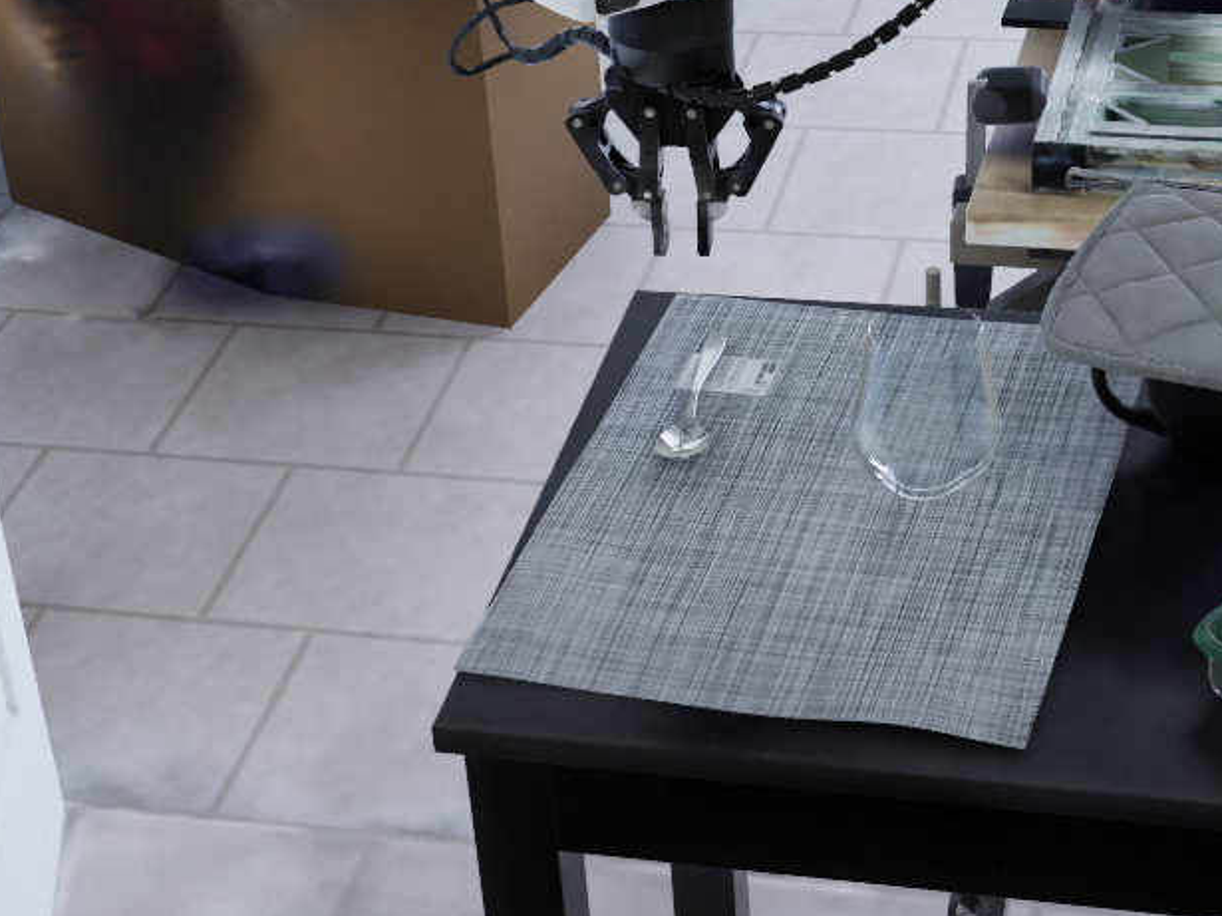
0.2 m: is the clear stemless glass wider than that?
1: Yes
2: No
2: No
